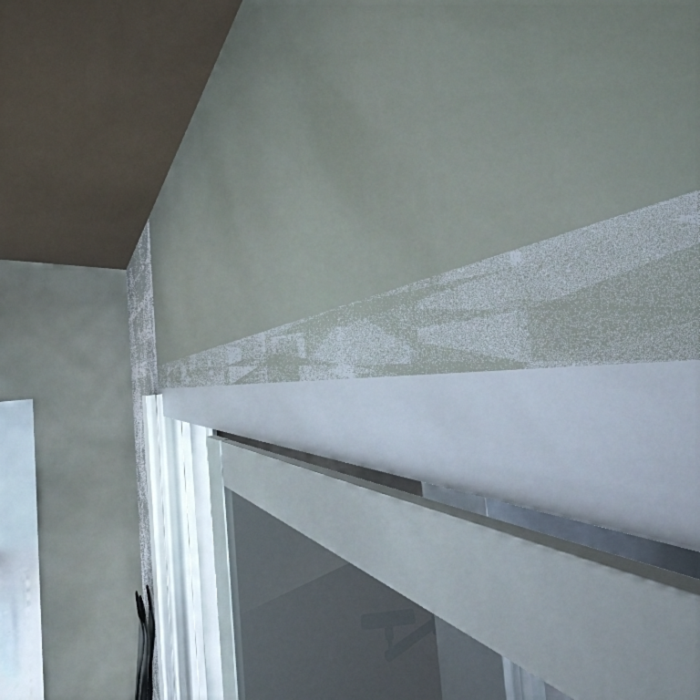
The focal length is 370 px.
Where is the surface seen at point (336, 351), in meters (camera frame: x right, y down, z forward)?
(-0.009, 0.001, 0.255)

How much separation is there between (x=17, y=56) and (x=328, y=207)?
0.437 meters

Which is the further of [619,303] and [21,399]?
[21,399]

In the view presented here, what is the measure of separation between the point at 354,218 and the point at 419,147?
0.060 metres

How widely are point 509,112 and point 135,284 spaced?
1079mm

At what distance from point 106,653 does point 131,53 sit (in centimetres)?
140.9

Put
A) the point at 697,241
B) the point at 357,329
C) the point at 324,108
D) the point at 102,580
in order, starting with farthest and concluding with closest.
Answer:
the point at 102,580
the point at 324,108
the point at 357,329
the point at 697,241

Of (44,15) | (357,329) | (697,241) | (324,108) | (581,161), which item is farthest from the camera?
(44,15)

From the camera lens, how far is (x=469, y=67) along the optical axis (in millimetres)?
165

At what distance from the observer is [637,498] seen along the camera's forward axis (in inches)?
4.77

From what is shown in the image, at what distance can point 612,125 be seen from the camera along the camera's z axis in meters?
0.123

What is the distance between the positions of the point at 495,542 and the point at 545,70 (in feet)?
0.594

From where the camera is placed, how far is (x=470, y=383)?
170 millimetres

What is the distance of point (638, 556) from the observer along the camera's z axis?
0.549ft

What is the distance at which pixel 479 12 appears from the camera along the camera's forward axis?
0.526 ft

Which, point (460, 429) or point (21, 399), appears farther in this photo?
point (21, 399)

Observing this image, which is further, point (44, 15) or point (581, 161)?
point (44, 15)

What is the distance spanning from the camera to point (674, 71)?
11.0 cm

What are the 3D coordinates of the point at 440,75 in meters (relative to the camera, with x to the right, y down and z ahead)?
(0.044, -0.132, 0.178)

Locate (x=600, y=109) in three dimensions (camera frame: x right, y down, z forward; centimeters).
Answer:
(8.5, -8.2, 12.6)

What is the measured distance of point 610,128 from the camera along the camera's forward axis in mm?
124

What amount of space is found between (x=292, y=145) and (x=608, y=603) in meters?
0.327

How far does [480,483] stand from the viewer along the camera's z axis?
0.551 feet
